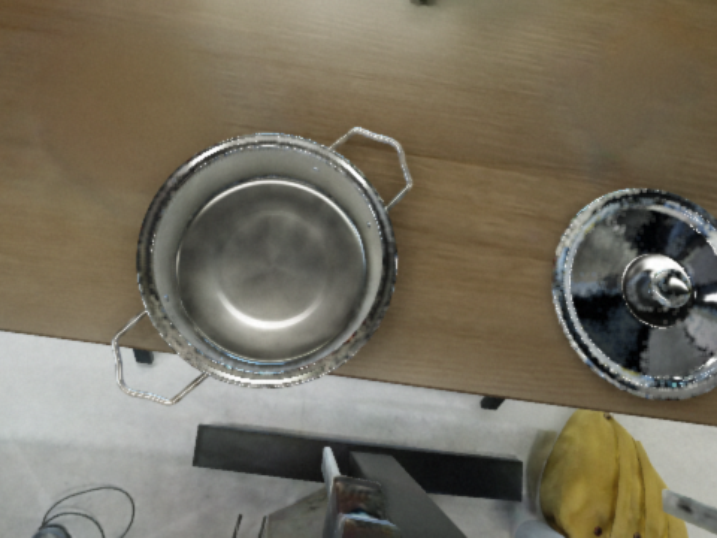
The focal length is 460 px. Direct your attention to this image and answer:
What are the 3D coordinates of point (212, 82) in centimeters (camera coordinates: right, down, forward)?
(-7.0, -8.9, 21.3)

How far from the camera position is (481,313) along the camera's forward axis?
0.214 m

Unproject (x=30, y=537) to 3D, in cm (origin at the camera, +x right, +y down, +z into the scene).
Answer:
(-57.3, 46.9, 74.9)

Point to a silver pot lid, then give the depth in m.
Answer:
(689,332), 0.223 m

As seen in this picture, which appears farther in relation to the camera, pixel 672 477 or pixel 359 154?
pixel 672 477

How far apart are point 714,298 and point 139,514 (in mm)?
896

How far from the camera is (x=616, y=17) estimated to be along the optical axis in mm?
252

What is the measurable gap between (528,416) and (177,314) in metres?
0.894

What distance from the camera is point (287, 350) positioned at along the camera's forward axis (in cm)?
19.6

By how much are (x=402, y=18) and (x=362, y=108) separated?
0.054 metres

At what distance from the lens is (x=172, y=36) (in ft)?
0.701

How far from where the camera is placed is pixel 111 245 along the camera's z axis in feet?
0.634

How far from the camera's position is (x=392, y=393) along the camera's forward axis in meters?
0.894

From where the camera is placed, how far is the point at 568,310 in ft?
0.707

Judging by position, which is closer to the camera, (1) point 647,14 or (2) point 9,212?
(2) point 9,212

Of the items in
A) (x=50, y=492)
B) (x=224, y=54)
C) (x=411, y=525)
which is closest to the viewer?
(x=224, y=54)

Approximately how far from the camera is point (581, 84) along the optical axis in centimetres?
24.2

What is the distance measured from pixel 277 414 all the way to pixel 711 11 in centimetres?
79.9
